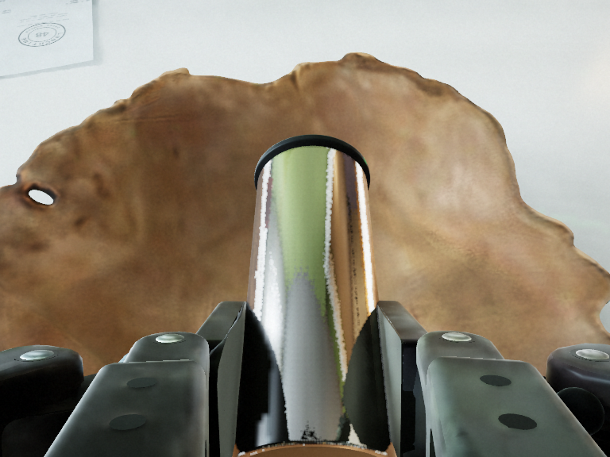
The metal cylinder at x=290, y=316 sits 0.104 meters from the camera.
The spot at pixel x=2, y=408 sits 0.065 meters from the camera.
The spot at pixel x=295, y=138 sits 0.139 meters from the camera.
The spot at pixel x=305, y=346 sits 0.100 meters from the camera.
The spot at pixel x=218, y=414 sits 0.078 meters from the camera.
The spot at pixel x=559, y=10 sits 0.397 meters from the camera.
